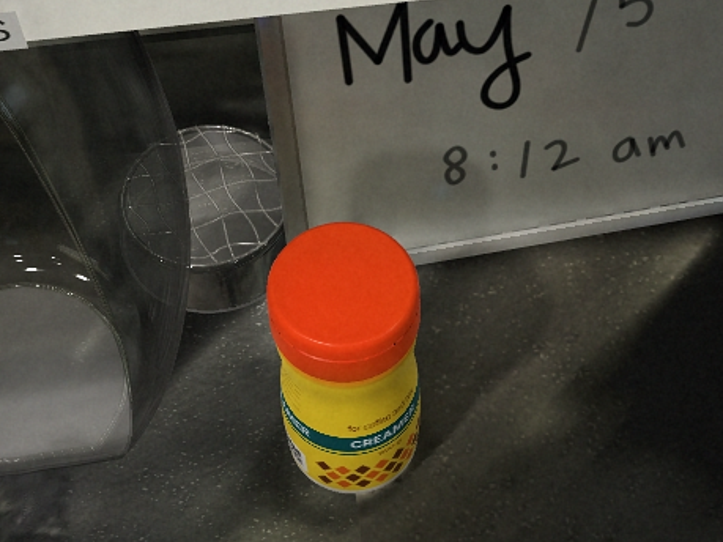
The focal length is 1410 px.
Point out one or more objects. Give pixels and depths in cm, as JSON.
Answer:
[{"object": "yellow bottle", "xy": [361, 454], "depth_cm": 70.9}]

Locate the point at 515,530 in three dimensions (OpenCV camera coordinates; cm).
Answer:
(8.2, 13.8, 75.0)

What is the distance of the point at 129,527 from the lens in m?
0.756

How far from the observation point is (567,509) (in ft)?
2.477

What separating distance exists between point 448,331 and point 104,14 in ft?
1.668

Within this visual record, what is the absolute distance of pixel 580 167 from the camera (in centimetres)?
80.7

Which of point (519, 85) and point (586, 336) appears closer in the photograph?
point (519, 85)

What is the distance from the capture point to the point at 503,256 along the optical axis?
2.755ft

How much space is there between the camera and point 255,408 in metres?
0.791

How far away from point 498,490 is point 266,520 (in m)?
0.126

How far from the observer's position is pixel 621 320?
32.07 inches

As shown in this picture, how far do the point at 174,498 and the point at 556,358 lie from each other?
229 mm

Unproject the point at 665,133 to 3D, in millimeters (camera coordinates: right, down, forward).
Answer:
(173, -78, 801)

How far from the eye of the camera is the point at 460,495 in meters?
0.761

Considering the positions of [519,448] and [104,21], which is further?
[519,448]

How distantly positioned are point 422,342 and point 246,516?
143mm

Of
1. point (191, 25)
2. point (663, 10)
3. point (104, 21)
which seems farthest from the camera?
point (191, 25)

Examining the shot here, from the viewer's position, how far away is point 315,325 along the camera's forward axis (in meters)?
0.623
